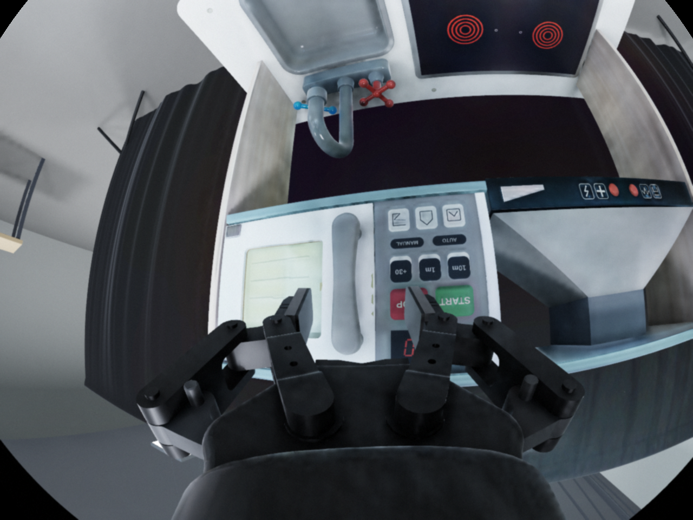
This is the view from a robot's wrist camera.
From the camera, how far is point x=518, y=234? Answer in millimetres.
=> 187 millimetres.
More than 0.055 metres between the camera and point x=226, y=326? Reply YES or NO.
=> YES.
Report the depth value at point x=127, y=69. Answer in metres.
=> 0.896 metres.
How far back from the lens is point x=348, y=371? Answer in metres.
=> 0.083 metres.
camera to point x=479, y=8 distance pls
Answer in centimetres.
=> 22.2 centimetres.
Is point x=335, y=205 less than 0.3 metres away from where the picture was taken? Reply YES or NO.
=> YES.
